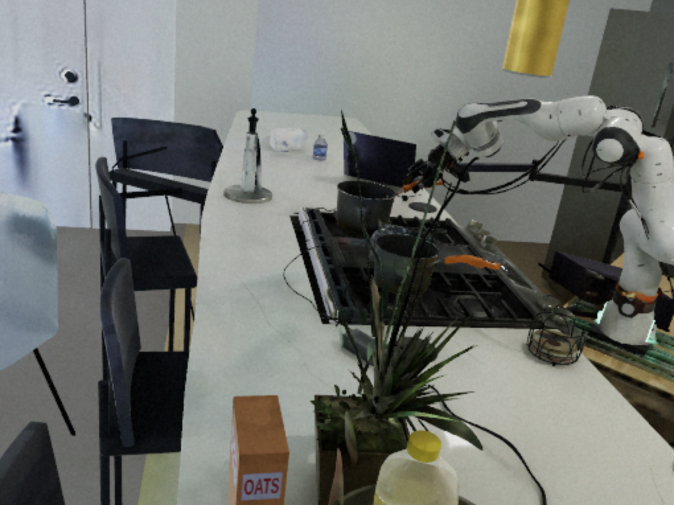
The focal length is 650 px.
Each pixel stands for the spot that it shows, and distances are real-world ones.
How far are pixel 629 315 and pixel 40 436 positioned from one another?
163.7 centimetres

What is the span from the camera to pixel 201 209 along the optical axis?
317.0 cm

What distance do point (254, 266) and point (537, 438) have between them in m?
0.902

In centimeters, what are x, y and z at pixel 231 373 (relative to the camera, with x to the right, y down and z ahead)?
(-21.3, 24.6, 131.3)

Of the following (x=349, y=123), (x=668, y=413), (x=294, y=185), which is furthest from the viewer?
(x=349, y=123)

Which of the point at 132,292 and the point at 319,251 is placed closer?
the point at 132,292

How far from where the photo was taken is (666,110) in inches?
123.84

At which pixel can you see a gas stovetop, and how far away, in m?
(426, 313), 1.603 m

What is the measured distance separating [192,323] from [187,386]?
2.098m

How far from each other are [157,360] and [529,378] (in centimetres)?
97.9

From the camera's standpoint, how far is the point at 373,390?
917mm

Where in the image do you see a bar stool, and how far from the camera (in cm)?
(148, 426), 151.6 cm

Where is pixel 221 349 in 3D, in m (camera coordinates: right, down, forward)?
(-0.249, 0.209, 1.392)

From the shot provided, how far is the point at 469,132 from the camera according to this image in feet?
6.461

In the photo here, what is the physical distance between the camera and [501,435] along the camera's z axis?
1.226m

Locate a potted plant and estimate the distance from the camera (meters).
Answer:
[352, 436], 0.874 meters

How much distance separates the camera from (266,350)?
140.8 centimetres

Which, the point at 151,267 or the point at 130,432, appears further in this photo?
the point at 151,267

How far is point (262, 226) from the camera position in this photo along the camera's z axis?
2.110 metres

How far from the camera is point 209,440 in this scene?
111.7 centimetres
